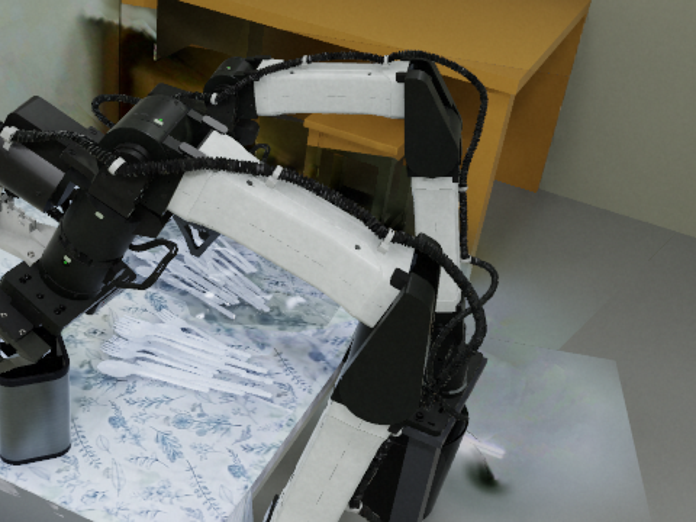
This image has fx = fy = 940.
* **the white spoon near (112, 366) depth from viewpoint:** 1.273 m
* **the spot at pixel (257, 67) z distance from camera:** 1.119 m
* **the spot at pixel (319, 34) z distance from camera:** 2.604 m
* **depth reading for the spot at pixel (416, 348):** 0.695 m
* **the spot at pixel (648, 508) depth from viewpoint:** 2.241 m
